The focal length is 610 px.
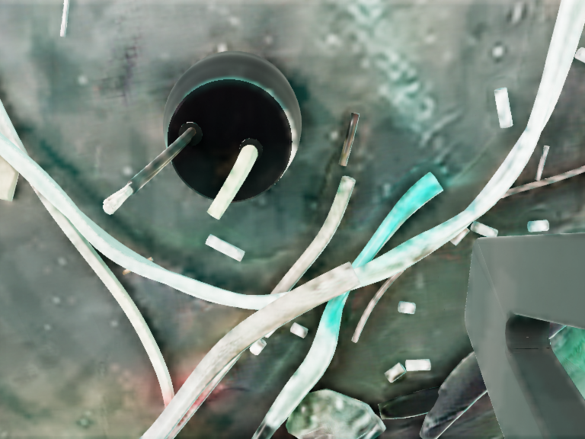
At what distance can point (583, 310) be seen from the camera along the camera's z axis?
0.211ft

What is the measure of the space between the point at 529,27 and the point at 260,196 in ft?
0.32

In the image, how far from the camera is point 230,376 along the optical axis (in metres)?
0.23

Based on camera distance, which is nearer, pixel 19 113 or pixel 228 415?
pixel 19 113

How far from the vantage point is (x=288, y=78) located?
194mm

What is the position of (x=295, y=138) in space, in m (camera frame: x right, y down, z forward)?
(0.001, -0.021, 0.161)

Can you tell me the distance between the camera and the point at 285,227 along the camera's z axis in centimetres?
20.9

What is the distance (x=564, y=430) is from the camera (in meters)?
0.07

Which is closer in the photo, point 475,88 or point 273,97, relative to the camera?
point 273,97

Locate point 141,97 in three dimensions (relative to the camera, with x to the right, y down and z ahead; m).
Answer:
(-0.048, -0.039, 0.193)

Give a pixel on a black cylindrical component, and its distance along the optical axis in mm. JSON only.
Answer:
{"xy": [228, 98], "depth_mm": 150}

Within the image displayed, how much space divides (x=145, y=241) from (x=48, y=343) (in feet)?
0.18

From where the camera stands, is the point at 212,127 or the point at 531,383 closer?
the point at 531,383

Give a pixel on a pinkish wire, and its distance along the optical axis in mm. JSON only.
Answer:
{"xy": [580, 170], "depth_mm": 207}

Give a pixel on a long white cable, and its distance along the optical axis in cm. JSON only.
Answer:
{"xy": [191, 390], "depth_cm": 19.2}

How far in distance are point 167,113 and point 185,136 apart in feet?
0.07

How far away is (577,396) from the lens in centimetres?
7.7

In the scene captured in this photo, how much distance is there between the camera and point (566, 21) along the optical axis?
0.17 m

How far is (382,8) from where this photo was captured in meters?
0.19

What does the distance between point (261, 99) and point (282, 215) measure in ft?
0.21
